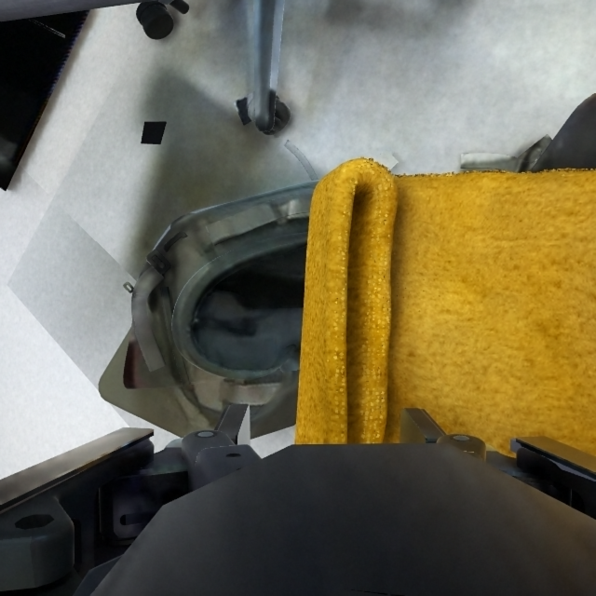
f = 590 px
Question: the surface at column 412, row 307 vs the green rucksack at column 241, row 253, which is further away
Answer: The farther one is the green rucksack at column 241, row 253.

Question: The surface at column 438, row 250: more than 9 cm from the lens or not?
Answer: yes

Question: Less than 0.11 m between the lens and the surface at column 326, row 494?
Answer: yes

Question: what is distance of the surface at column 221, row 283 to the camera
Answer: Approximately 62.1 cm.

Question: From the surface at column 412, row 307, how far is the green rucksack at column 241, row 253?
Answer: I get 40.9 cm.

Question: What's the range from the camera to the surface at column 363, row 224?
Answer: Maybe 22.9 cm.

